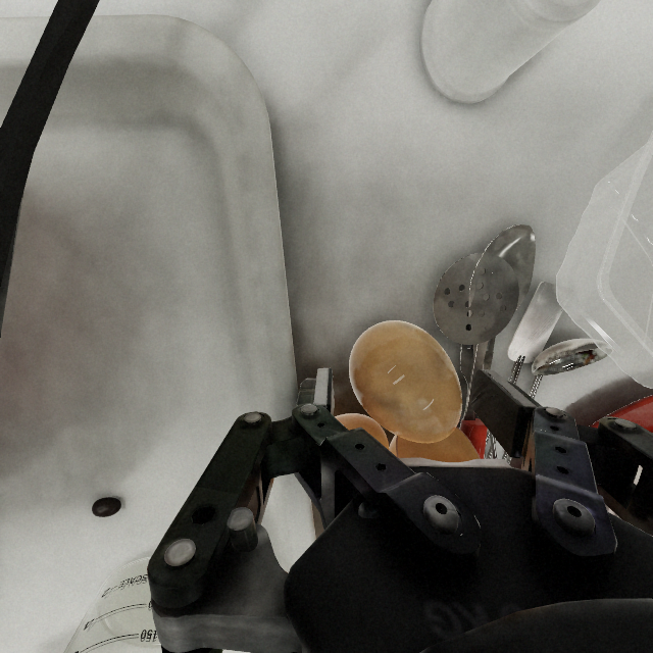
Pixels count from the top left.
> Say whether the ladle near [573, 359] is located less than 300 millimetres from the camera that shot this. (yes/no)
Yes
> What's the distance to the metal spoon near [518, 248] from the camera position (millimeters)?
Around 165 millimetres
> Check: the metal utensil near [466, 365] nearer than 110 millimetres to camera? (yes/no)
No
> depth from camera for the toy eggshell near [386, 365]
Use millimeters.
Around 136 millimetres
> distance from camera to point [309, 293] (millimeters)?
Around 163 millimetres
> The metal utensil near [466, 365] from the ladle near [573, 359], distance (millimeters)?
Around 66 millimetres
